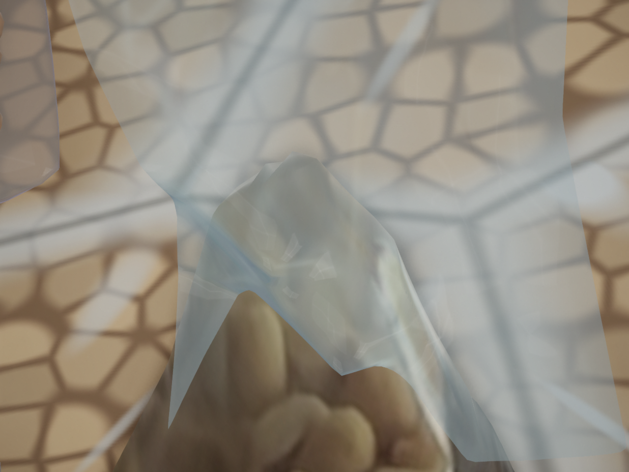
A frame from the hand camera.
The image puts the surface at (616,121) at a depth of 107 millimetres.
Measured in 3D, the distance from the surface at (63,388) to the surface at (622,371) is 88 millimetres.
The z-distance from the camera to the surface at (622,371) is 104 millimetres.
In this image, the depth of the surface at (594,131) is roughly 108 millimetres.
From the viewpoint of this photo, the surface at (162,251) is 122 millimetres away.
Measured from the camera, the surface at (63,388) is 121 millimetres away.
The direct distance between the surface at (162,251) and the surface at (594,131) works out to 71 millimetres.
